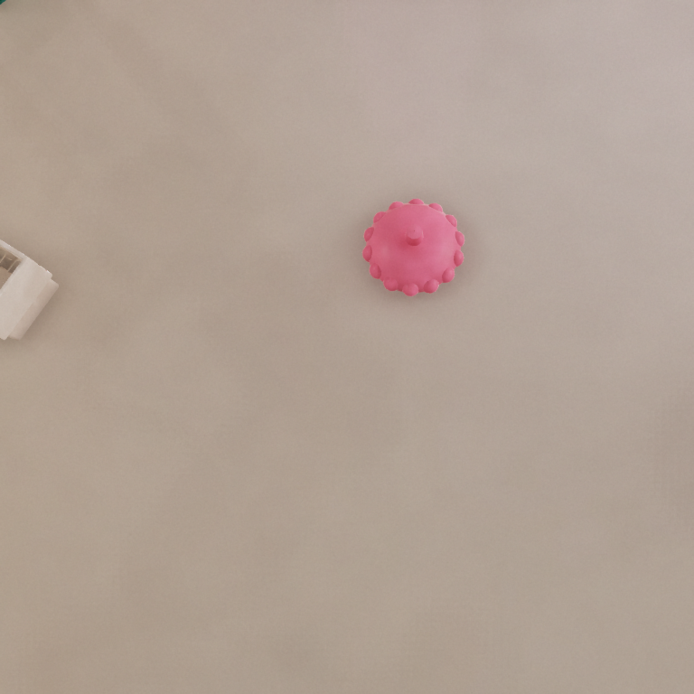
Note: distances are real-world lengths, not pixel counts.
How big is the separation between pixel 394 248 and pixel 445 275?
0.048 feet

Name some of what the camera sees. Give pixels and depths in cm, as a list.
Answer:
- pink round toy (406, 262): 17.7 cm

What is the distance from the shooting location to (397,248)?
0.583 ft

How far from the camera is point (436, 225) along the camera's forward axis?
17.9 cm

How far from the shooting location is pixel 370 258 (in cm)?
18.3

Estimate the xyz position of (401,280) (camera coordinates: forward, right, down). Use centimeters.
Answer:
(17.9, 1.4, -1.7)

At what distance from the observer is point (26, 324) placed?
0.187m

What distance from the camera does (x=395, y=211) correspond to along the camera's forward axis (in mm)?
182

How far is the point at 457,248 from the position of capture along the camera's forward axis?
0.594 feet

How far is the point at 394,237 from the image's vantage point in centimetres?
17.8

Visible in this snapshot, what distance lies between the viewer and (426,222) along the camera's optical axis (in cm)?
17.9

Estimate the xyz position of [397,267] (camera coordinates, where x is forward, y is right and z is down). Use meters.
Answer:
(0.178, 0.013, -0.020)
